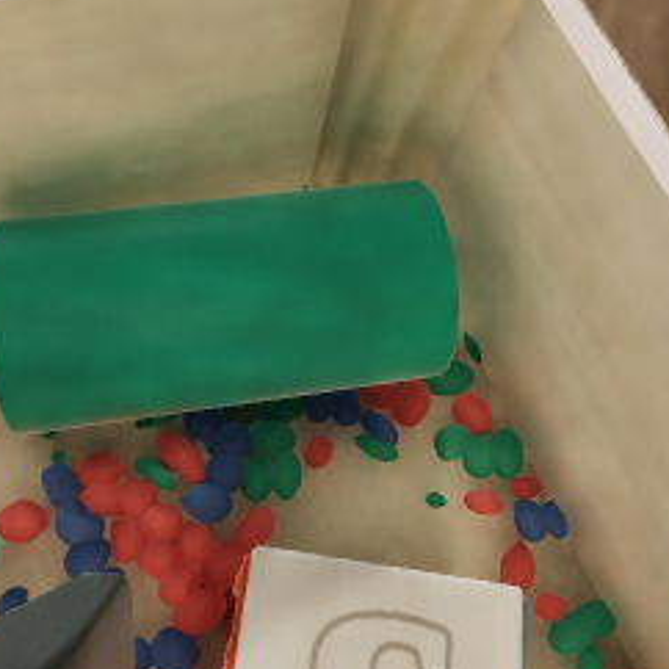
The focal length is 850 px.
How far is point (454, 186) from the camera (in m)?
0.126
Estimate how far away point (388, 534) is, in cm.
12.2
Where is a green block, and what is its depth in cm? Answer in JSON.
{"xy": [244, 338], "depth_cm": 10.6}
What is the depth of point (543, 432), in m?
0.123
